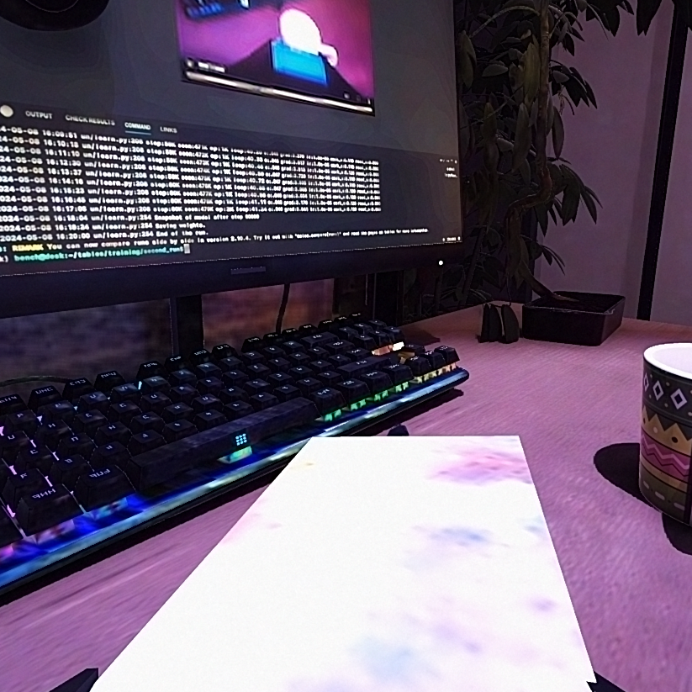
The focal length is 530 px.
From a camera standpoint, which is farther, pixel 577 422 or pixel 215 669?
pixel 577 422

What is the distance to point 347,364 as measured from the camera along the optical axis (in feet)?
1.305

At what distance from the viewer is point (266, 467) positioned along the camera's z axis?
0.300 meters

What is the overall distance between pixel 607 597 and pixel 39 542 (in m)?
0.239

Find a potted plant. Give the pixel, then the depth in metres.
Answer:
[543, 312], 0.617 metres

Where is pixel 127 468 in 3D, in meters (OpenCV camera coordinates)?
(-0.108, 0.060, 0.267)

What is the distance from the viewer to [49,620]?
0.211 m

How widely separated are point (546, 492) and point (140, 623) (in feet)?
0.698

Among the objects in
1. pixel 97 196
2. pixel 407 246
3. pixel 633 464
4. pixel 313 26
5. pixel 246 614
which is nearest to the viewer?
pixel 246 614

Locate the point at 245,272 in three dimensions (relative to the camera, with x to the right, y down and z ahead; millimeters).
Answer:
(-69, -50, 361)

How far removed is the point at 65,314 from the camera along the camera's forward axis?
40.0 cm

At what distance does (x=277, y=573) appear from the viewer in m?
0.114

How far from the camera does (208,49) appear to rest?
0.326m

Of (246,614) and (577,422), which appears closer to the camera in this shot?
(246,614)

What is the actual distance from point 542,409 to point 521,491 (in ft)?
0.970

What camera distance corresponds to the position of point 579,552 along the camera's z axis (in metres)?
0.252

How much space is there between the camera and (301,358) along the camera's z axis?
40.0 cm

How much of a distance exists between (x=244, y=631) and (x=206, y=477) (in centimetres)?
19.7

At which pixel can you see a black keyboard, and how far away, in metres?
[62, 498], 0.236 metres
